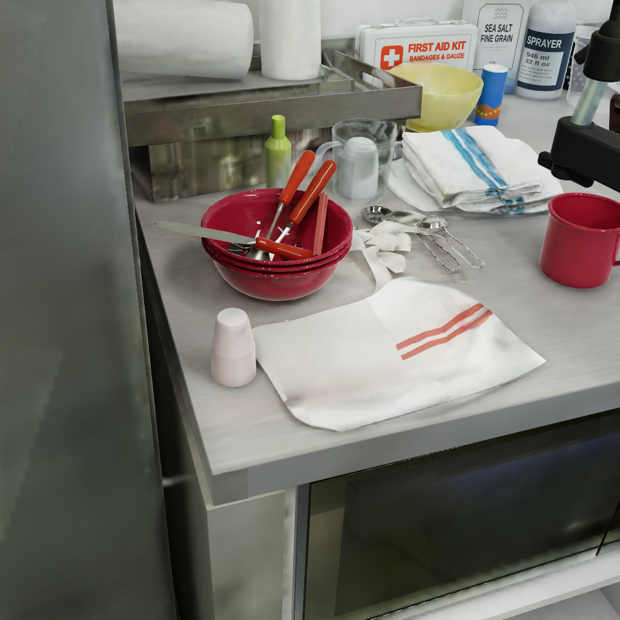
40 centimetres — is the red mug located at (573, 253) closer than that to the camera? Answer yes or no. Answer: No.
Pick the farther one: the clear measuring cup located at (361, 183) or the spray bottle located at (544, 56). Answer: The spray bottle.
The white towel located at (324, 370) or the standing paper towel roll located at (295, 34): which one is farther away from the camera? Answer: The standing paper towel roll.
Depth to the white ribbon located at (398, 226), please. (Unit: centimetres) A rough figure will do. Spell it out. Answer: Ninety centimetres.
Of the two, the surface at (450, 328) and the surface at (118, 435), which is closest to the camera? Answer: The surface at (118, 435).
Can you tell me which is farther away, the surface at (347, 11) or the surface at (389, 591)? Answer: The surface at (347, 11).
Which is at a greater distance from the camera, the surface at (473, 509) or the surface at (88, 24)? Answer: The surface at (473, 509).
